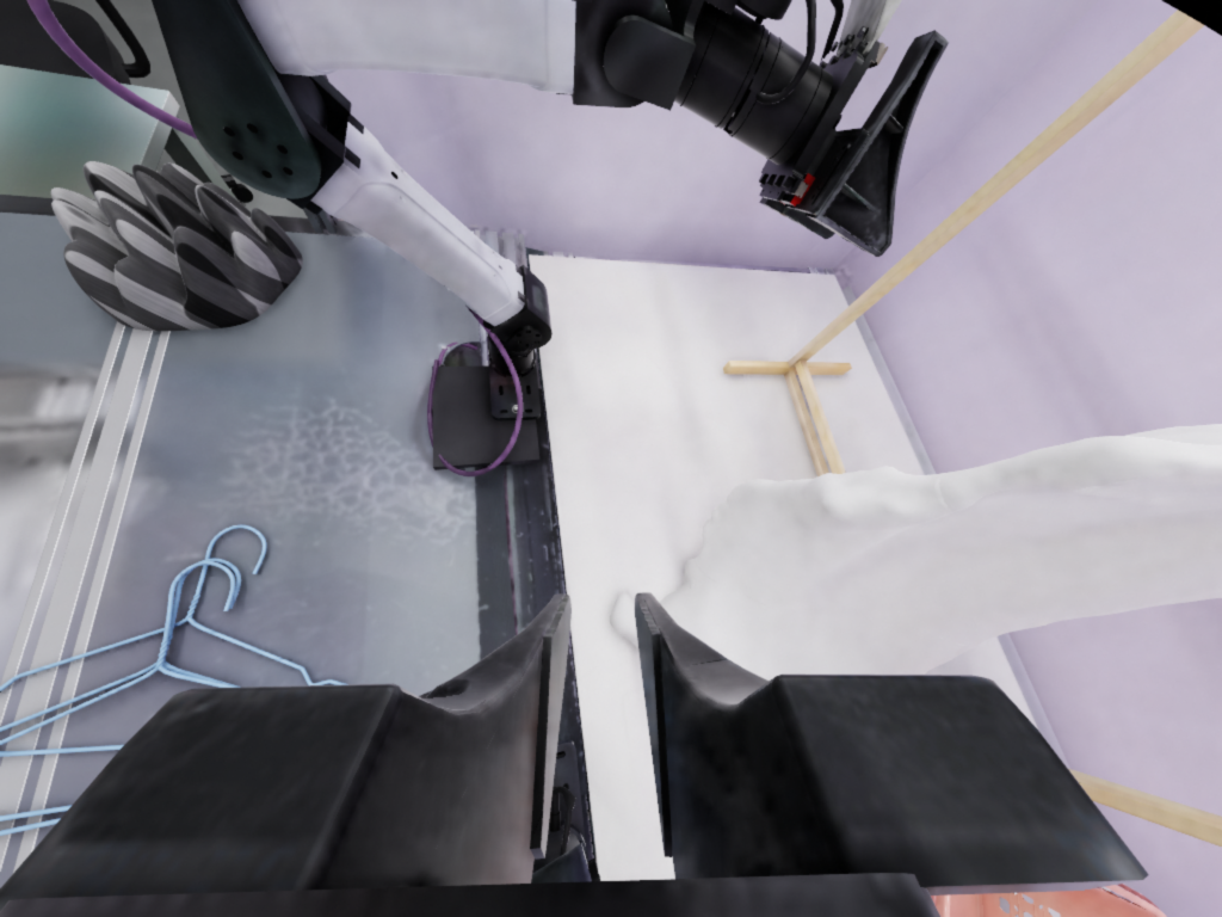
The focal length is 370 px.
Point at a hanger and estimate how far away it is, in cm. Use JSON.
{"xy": [159, 666], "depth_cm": 37.3}
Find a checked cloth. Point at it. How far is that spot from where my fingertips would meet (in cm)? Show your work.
Where the fingertips would meet: pixel (602, 591), depth: about 13.7 cm
Checked cloth: pixel (148, 245), depth: about 44.3 cm
Ahead = object depth - fingertip depth = 44.3 - 13.7 = 30.6 cm
Right of the fingertips: about -55.1 cm
Down from the fingertips: about -30.3 cm
Total distance = sqrt(ahead^2 + right^2 + down^2) = sqrt(30.6^2 + (-55.1)^2 + (-30.3)^2) = 69.9 cm
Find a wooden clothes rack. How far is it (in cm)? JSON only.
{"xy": [1112, 85], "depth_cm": 31.9}
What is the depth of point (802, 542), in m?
0.401
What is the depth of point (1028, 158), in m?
0.373
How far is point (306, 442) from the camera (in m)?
0.490
